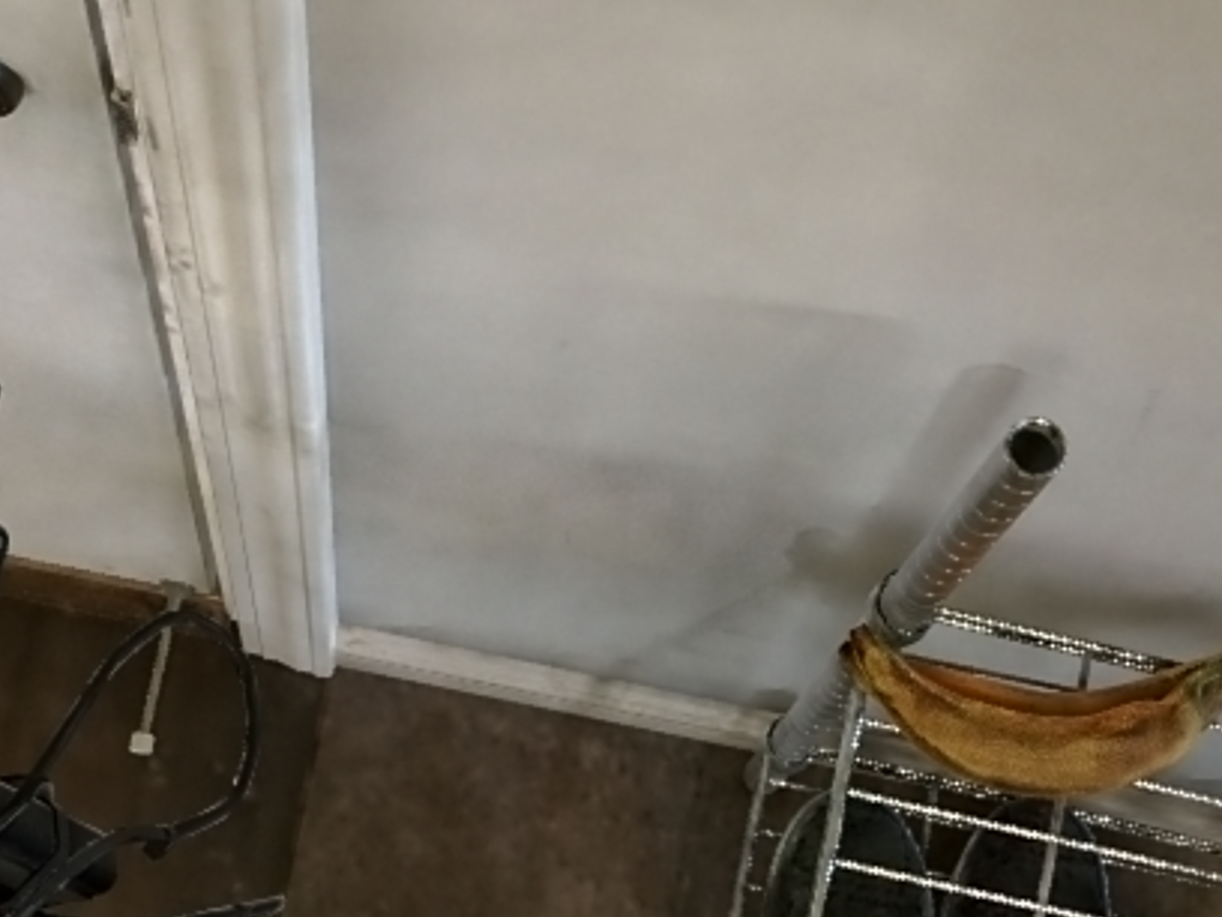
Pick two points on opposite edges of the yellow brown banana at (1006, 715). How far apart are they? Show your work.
Physical size: about 13.2 cm
Opposite edges: (880, 705), (1200, 731)
Size in pixels = sqrt((1200 - 880)^2 + (731 - 705)^2) = 321 px
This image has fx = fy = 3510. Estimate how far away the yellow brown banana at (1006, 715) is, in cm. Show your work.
Depth = focal length * physical size / size in pixels = 3510 * 13.2 / 321 = 144.3 cm
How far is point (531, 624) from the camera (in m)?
1.906
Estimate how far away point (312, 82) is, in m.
1.111
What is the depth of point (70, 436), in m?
1.707
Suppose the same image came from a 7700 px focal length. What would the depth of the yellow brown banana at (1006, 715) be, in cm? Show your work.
Depth = focal length * physical size / size in pixels = 7700 * 13.2 / 321 = 316.6 cm
